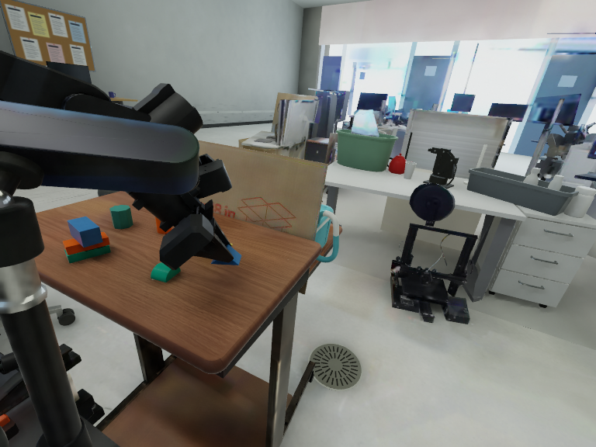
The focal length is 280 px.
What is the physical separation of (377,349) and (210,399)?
2.453ft

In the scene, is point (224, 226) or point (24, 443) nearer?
point (24, 443)

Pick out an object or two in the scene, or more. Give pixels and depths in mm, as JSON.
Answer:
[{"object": "blue block", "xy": [88, 230], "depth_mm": 453}, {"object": "green rectangular block", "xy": [98, 251], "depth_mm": 489}]

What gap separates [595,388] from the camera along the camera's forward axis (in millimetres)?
1205

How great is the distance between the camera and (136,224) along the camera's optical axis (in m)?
0.61

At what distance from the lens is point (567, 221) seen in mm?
1433

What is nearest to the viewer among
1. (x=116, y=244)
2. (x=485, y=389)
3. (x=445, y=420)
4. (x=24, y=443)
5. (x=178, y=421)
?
(x=24, y=443)

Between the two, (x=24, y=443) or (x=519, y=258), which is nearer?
(x=24, y=443)

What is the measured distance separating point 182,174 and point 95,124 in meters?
0.05

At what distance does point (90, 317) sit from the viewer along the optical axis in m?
1.34

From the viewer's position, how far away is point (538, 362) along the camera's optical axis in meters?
1.31

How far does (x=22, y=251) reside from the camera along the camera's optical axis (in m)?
0.14

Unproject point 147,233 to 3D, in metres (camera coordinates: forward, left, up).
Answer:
(0.579, 0.311, -0.022)

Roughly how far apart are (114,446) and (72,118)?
12.25 inches

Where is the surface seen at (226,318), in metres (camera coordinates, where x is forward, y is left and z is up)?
(0.383, 0.098, -0.130)

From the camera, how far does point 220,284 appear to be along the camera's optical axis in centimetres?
44.9

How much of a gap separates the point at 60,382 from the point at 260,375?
1093 millimetres

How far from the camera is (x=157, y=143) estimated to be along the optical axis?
0.519ft
